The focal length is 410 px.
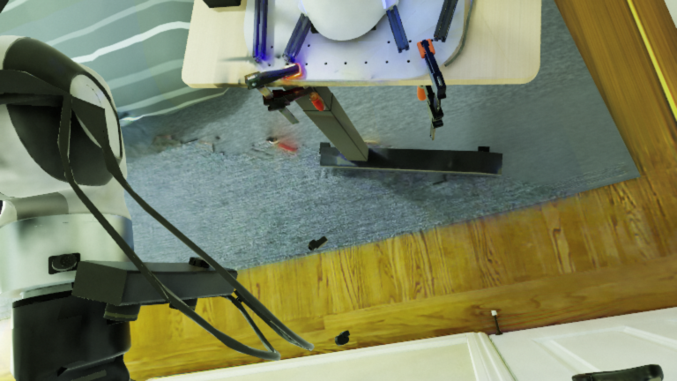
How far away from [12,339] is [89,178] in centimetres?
12.1

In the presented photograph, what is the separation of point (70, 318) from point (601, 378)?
636mm

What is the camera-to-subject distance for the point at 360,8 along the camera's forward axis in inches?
26.80

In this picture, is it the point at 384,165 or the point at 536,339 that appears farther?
the point at 384,165

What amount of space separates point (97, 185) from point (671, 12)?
1.889 meters

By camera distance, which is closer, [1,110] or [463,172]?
[1,110]

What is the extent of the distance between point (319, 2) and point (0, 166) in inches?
21.77

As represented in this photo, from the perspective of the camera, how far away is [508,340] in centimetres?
121.8

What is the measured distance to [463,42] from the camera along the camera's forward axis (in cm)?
69.5

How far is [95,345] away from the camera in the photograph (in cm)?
28.1

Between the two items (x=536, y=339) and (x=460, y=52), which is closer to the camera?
(x=460, y=52)

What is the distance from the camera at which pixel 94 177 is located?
0.275 metres

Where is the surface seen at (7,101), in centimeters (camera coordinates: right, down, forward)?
(-16.2, -4.3, 19.9)

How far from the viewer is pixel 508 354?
3.418 ft

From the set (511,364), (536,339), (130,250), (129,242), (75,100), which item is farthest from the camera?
(536,339)

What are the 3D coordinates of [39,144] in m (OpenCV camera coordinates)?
(-0.164, -0.025, 0.223)

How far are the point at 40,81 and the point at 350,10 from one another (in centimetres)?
55.4

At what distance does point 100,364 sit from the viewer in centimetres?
30.6

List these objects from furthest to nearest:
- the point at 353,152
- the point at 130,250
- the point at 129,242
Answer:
the point at 353,152
the point at 129,242
the point at 130,250

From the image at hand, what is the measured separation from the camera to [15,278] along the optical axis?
0.272m

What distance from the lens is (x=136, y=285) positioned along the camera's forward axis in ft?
0.791

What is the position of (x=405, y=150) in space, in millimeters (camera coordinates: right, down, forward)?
(247, -149, 1510)

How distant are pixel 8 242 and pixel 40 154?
9.9 cm
